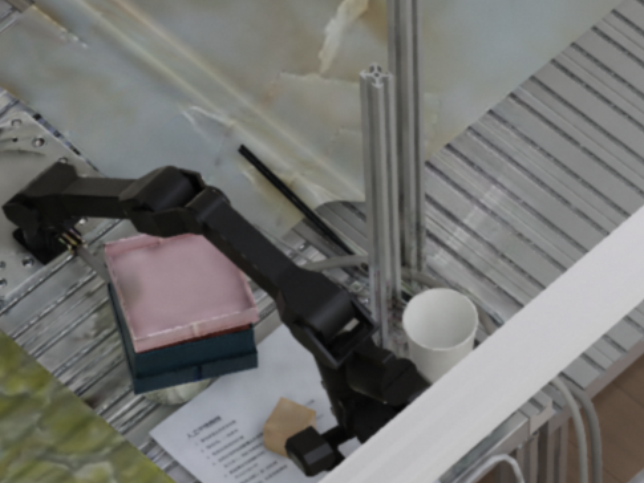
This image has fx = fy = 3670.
<question>Looking at this photo, what's the depth of the spot at <509, 226>? Reply in plain English.</question>
<answer>By my estimate, the spot at <509, 226> is 15.7 feet from the camera.</answer>
<question>Looking at this photo, what's the depth of the spot at <25, 348>? Reply in plain English.</question>
<answer>By my estimate, the spot at <25, 348> is 15.1 feet from the camera.</answer>
<question>Looking at this photo, what's the depth of the spot at <186, 238>? Reply in plain English.</question>
<answer>By my estimate, the spot at <186, 238> is 14.8 feet from the camera.</answer>
